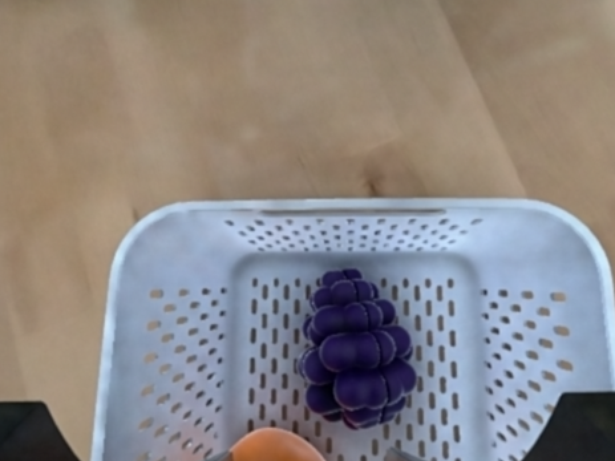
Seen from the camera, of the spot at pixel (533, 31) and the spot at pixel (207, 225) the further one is the spot at pixel (533, 31).
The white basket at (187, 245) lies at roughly 15.2 cm from the camera.
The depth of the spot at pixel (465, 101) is 20.3 cm.
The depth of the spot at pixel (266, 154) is 21.2 cm.
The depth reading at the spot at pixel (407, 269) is 19.3 cm.
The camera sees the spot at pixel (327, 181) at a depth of 20.6 cm.
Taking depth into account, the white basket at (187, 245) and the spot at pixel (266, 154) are 8.0 cm apart.
